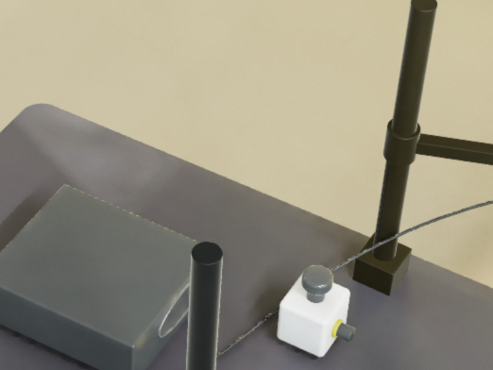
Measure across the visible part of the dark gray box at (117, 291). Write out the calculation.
Real size ≈ 25.5 cm
Endpoints: (10, 241), (183, 322)
Apparent size = √((183 - 10)² + (322 - 241)²) = 191 px
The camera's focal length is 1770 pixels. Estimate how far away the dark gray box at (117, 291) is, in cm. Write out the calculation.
Depth = focal length · real size / apparent size = 1770 · 25.5 / 191 = 236.3 cm
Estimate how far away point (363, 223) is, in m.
3.582
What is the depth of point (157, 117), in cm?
375.0
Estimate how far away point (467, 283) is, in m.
2.508
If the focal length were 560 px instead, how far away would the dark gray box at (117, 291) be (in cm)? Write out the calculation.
Depth = focal length · real size / apparent size = 560 · 25.5 / 191 = 74.8 cm
